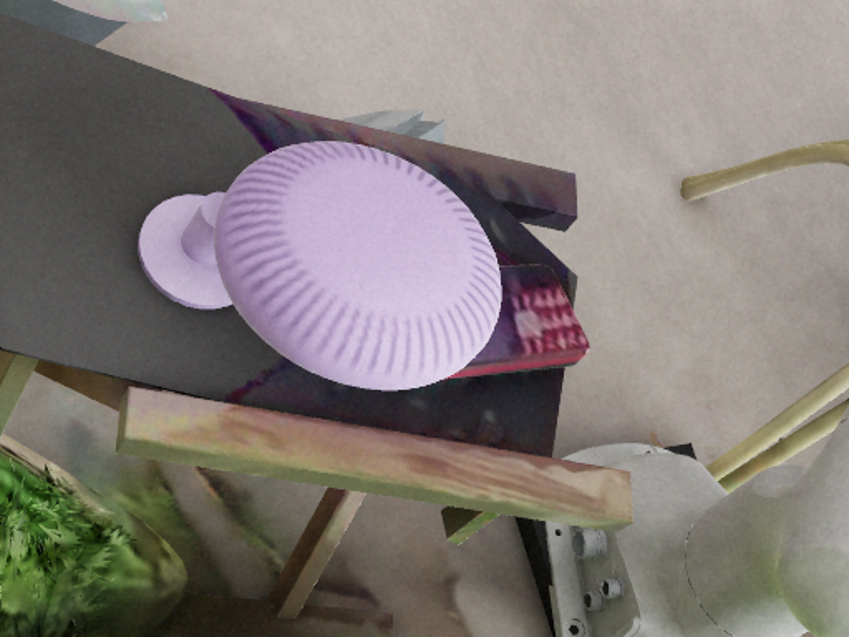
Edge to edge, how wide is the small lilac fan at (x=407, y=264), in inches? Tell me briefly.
Looks like 6.5 inches.
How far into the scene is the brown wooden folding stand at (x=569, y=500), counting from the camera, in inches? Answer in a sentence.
That's 37.8 inches.
